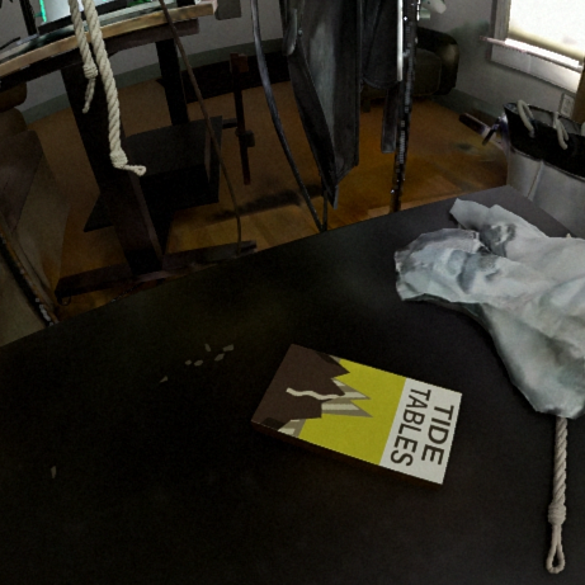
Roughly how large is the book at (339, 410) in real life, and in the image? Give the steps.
Actual span ≈ 17.1 cm
Edges: (268, 389), (451, 443)
Span in pixels = √((451 - 268)² + (443 - 389)²) = 191 px
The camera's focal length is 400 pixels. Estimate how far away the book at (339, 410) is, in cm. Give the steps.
Depth = focal length × actual span / span in pixels = 400 × 17.1 / 191 = 35.8 cm
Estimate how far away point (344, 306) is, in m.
0.447
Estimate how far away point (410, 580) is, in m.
0.258
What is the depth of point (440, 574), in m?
0.258
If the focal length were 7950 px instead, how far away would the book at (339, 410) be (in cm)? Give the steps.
Depth = focal length × actual span / span in pixels = 7950 × 17.1 / 191 = 711.8 cm
